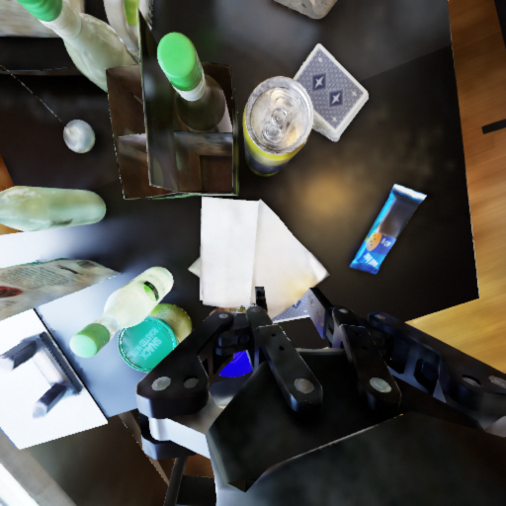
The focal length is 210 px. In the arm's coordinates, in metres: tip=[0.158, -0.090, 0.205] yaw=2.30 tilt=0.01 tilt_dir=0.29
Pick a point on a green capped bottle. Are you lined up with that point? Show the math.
Green capped bottle: at (106, 49)
Spot straight below the gripper: (267, 250)
Offset right in the picture ≈ -0.154 m
Offset up in the picture ≈ 0.198 m
Picture right, in the arm's axes = (cos(yaw), sin(yaw)) = (cos(2.30), sin(2.30)) = (-0.666, 0.746)
Picture up, in the arm's axes = (-sin(yaw), cos(yaw)) = (-0.746, -0.666)
Move = offset right × picture right + offset up × picture up = -0.154 × (-0.666, 0.746) + 0.198 × (-0.746, -0.666) = (-0.045, -0.247) m
Target = tip + move = (0.158, -0.090) + (-0.045, -0.247) = (0.113, -0.337) m
Distance to move = √((-0.045)² + (-0.247)²) = 0.251 m
Lined up (within 0.02 m)? 0.251 ≥ 0.02, so no
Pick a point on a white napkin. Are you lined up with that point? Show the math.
White napkin: at (227, 270)
Spot straight below the gripper: (267, 250)
Offset right in the picture ≈ -0.063 m
Offset up in the picture ≈ -0.031 m
Picture right, in the arm's axes = (cos(yaw), sin(yaw)) = (cos(2.30), sin(2.30)) = (-0.666, 0.746)
Picture up, in the arm's axes = (-sin(yaw), cos(yaw)) = (-0.746, -0.666)
Move = offset right × picture right + offset up × picture up = -0.063 × (-0.666, 0.746) + (-0.031) × (-0.746, -0.666) = (0.065, -0.026) m
Target = tip + move = (0.158, -0.090) + (0.065, -0.026) = (0.223, -0.116) m
Distance to move = √(0.065² + (-0.026)²) = 0.070 m
Lined up (within 0.02 m)? 0.070 ≥ 0.02, so no
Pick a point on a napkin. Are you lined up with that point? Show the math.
Napkin: at (273, 266)
Spot straight below the gripper: (267, 250)
Offset right in the picture ≈ 0.011 m
Offset up in the picture ≈ -0.027 m
Picture right, in the arm's axes = (cos(yaw), sin(yaw)) = (cos(2.30), sin(2.30)) = (-0.666, 0.746)
Picture up, in the arm's axes = (-sin(yaw), cos(yaw)) = (-0.746, -0.666)
Move = offset right × picture right + offset up × picture up = 0.011 × (-0.666, 0.746) + (-0.027) × (-0.746, -0.666) = (0.013, 0.026) m
Target = tip + move = (0.158, -0.090) + (0.013, 0.026) = (0.171, -0.064) m
Distance to move = √(0.013² + 0.026²) = 0.029 m
Lined up (within 0.02 m)? 0.029 ≥ 0.02, so no
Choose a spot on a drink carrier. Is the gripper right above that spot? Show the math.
Drink carrier: at (142, 160)
Spot straight below the gripper: (267, 250)
Offset right in the picture ≈ -0.158 m
Offset up in the picture ≈ 0.119 m
Picture right, in the arm's axes = (cos(yaw), sin(yaw)) = (cos(2.30), sin(2.30)) = (-0.666, 0.746)
Picture up, in the arm's axes = (-sin(yaw), cos(yaw)) = (-0.746, -0.666)
Move = offset right × picture right + offset up × picture up = -0.158 × (-0.666, 0.746) + 0.119 × (-0.746, -0.666) = (0.016, -0.197) m
Target = tip + move = (0.158, -0.090) + (0.016, -0.197) = (0.174, -0.287) m
Distance to move = √(0.016² + (-0.197)²) = 0.198 m
Lined up (within 0.02 m)? 0.198 ≥ 0.02, so no
